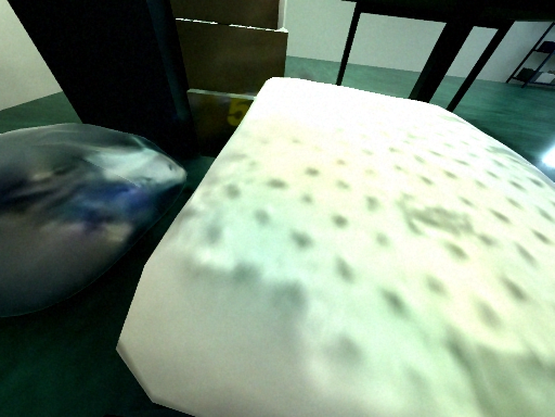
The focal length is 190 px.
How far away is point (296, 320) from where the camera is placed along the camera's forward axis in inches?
1.96

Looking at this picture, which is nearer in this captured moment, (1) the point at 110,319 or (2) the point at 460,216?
(2) the point at 460,216

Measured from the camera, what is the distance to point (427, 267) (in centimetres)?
6.6

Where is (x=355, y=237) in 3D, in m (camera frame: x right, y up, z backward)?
(0.028, -0.010, -0.070)

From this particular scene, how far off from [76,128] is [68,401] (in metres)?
0.778

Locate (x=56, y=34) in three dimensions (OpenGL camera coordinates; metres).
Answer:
(-0.849, 0.669, -0.744)

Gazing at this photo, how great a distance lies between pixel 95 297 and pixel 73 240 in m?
0.210

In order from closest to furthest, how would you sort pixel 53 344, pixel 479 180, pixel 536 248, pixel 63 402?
pixel 536 248 < pixel 479 180 < pixel 63 402 < pixel 53 344

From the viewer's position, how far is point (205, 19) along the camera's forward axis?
2.449 ft

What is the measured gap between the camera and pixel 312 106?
16.1 centimetres

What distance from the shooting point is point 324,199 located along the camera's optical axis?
0.083 metres

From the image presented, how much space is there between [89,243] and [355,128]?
61.2cm

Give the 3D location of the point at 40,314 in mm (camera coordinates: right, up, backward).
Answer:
(-613, -274, -501)

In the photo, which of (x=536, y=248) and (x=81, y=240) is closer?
(x=536, y=248)

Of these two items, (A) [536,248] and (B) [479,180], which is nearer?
(A) [536,248]

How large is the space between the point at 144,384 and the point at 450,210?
0.122 m

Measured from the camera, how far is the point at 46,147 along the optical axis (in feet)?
1.719

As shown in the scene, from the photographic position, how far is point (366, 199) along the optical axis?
0.085 m

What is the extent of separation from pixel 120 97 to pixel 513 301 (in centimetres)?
126.3

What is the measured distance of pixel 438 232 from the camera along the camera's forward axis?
0.078 metres

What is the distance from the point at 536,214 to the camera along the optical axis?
95mm

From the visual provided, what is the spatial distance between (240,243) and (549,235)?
0.136 m

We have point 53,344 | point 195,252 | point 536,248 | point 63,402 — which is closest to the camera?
point 195,252
